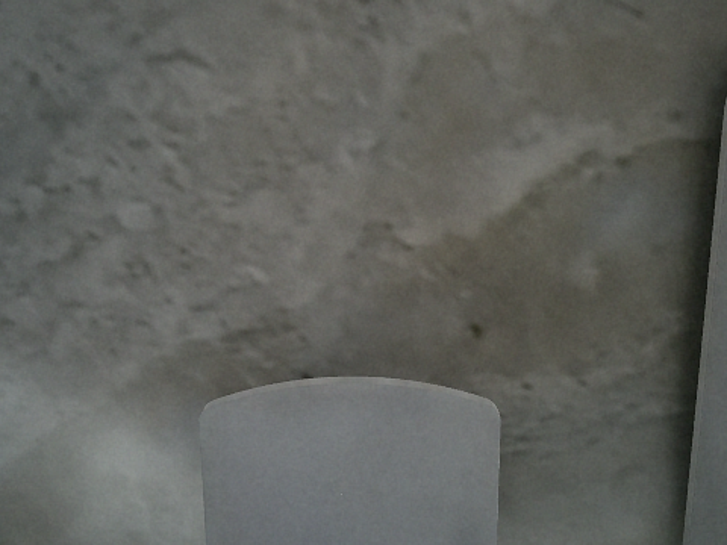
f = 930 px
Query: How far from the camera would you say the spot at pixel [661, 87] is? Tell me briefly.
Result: Close to 4 inches.
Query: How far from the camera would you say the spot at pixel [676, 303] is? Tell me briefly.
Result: Close to 4 inches.
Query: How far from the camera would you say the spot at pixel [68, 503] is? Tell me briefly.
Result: Close to 5 inches.
